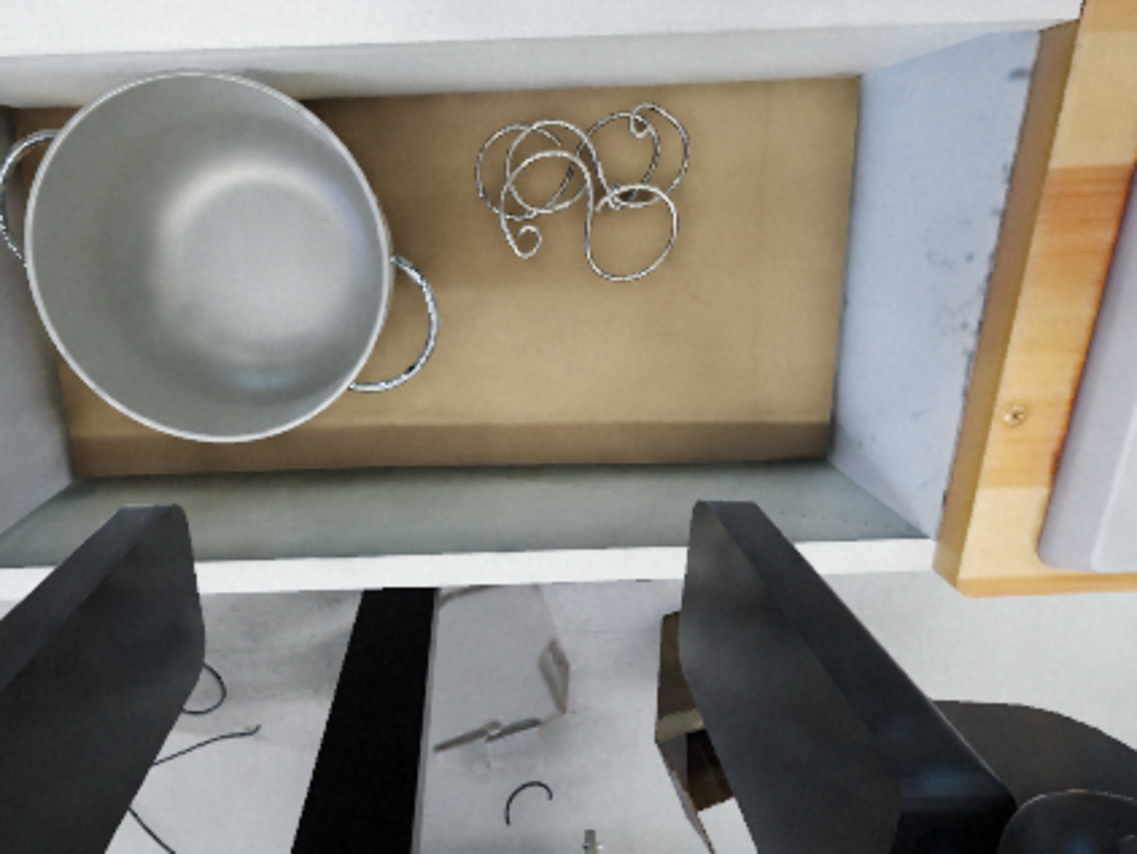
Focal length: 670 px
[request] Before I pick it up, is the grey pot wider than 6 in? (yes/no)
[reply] no
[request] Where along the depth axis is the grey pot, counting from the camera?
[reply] 11.0 in
